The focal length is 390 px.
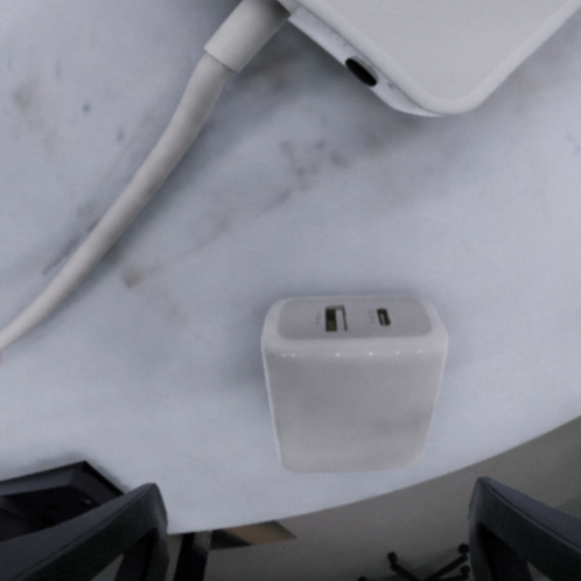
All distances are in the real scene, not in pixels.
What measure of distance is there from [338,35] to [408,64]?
0.51 inches

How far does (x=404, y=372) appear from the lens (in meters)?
0.089

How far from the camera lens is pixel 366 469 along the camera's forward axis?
10.7 centimetres

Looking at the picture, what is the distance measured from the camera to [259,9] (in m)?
0.062

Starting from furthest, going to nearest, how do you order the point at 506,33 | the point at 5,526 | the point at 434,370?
the point at 5,526 → the point at 434,370 → the point at 506,33

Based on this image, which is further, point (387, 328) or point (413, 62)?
point (387, 328)

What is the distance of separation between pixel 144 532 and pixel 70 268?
7.7cm

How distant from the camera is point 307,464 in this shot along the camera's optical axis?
0.107 m

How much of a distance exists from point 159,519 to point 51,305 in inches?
2.98

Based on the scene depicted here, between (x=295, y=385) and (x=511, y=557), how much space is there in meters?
0.070

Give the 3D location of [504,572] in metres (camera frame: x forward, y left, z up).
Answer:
(0.062, -0.048, -0.066)

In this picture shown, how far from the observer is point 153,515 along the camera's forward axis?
7.9 centimetres

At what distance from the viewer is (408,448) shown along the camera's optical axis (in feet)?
0.335

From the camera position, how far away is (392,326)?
0.093 m

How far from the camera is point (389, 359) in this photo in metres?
0.087

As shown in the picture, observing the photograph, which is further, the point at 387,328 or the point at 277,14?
the point at 387,328

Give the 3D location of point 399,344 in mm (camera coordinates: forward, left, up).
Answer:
(87, -25, -13)
